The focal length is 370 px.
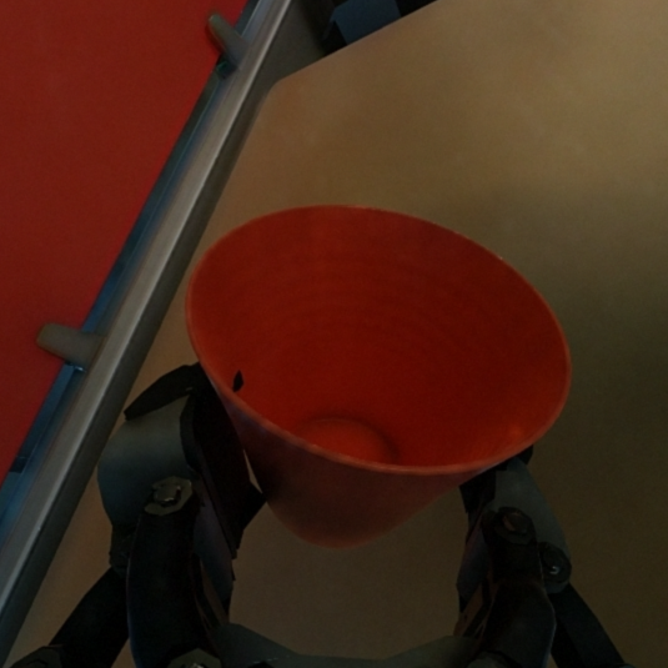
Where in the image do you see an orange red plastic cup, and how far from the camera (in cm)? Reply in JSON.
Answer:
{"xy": [445, 361], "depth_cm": 11.6}

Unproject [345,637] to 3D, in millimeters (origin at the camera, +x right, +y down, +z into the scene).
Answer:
(8, 228, 249)

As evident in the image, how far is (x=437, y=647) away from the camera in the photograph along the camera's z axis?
0.053 meters

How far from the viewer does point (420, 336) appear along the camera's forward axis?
0.396 ft

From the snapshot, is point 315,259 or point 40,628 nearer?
point 315,259

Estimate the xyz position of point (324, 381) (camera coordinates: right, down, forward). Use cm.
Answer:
(-0.3, 1.9, 14.1)

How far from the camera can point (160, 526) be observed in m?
0.065

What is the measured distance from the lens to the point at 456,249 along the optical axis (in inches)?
4.11

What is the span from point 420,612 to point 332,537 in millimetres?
202

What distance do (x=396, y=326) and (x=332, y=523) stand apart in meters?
0.065

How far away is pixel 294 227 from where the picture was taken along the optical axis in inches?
4.02

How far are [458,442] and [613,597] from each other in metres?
0.185

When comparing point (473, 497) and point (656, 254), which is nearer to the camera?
point (473, 497)

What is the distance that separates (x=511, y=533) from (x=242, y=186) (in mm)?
700

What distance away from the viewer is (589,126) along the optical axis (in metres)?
0.343

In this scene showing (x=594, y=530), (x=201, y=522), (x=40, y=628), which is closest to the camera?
(x=201, y=522)

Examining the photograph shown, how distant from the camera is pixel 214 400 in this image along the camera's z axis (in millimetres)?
93

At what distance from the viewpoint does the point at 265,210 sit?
23.87 inches
